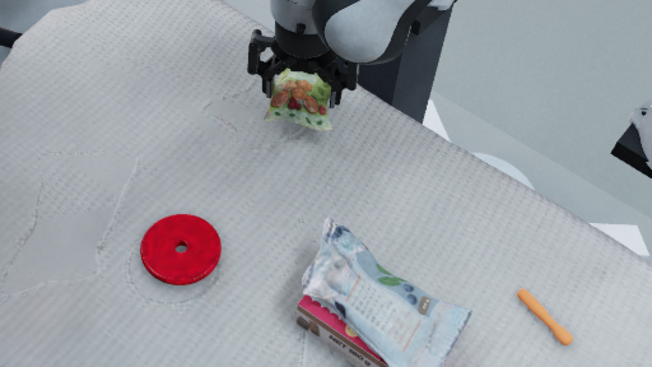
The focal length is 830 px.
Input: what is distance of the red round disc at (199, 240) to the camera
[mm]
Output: 1013 mm
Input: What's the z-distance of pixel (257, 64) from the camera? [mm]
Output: 1078 mm
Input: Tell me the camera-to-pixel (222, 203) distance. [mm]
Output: 1059 mm
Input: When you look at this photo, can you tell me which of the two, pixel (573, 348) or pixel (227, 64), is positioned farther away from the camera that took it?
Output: Pixel (227, 64)
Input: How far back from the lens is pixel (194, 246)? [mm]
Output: 1007 mm
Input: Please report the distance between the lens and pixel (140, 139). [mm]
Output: 1108 mm
